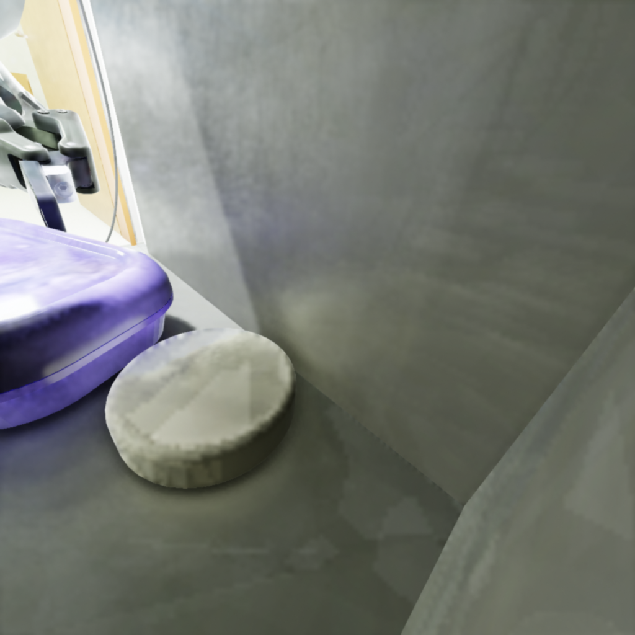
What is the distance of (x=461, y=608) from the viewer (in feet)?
0.094

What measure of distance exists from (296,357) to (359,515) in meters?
0.050

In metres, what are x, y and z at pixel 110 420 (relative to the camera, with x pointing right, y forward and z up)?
(-0.047, 0.066, -0.023)

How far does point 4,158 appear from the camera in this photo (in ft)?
0.499

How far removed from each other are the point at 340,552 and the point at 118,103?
0.191 meters

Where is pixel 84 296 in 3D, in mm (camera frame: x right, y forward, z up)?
(-63, 78, 6)

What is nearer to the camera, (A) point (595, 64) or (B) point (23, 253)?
(A) point (595, 64)

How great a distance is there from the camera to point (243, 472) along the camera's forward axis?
6.9 cm

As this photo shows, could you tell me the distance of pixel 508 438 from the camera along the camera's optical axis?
0.058 m

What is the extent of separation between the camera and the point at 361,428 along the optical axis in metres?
0.087

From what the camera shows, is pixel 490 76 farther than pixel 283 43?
No

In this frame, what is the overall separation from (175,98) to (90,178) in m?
0.117

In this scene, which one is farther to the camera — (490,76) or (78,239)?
(78,239)

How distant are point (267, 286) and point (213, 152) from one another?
0.047 meters

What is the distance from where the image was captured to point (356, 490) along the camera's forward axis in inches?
2.83

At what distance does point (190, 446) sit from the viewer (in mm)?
62

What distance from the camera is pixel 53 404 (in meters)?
0.076
